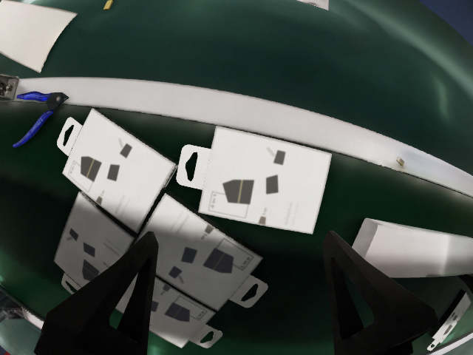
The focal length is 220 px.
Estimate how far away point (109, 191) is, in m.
0.232
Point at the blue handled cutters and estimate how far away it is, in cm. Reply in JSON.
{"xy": [59, 97], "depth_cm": 22.6}
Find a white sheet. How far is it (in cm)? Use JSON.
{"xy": [38, 29], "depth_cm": 21.8}
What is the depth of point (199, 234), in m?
0.238
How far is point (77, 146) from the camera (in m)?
0.227
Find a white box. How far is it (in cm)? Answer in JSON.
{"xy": [259, 172], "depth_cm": 23.5}
